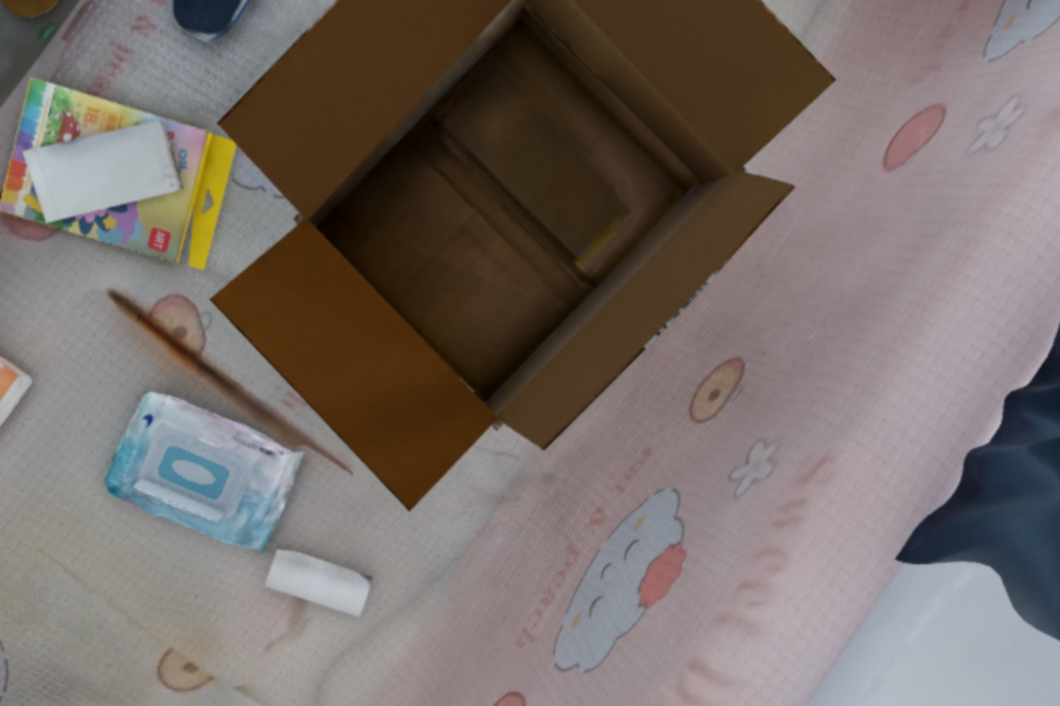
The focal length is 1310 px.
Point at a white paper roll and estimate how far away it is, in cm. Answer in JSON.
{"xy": [284, 570], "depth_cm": 128.3}
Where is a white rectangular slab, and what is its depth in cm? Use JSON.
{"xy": [116, 169], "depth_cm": 123.1}
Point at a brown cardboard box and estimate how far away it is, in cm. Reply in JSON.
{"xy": [463, 214], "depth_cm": 126.6}
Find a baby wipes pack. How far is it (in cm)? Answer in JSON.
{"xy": [248, 468], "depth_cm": 126.5}
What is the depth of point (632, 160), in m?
1.28
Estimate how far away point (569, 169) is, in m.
1.27
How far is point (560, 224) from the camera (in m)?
1.27
